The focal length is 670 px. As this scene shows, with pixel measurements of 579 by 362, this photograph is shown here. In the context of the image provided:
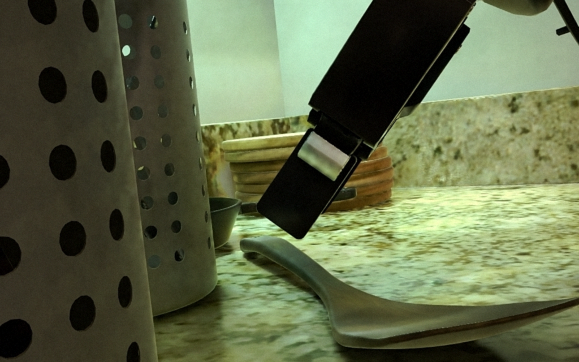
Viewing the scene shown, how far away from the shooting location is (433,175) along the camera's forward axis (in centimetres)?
78.1

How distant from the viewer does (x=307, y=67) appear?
89.0cm

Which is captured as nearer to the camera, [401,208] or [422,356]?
[422,356]

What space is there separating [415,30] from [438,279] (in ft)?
0.632

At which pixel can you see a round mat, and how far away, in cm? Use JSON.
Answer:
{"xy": [248, 157], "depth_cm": 67.8}

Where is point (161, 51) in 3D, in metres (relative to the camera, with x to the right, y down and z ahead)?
(-0.065, -0.067, 0.342)

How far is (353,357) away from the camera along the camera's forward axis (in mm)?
259

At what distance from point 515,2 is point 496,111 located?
0.488 meters

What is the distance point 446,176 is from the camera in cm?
77.2

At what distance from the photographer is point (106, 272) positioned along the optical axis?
139 millimetres

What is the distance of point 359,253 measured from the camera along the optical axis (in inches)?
17.82

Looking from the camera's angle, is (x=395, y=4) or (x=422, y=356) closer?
(x=395, y=4)

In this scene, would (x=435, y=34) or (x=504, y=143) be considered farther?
(x=504, y=143)

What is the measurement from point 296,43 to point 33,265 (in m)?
0.801

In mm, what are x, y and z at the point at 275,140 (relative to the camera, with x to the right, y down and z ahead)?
(-14, -40, 660)

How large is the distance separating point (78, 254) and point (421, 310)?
188mm

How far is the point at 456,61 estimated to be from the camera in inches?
30.38

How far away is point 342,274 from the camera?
1.308 feet
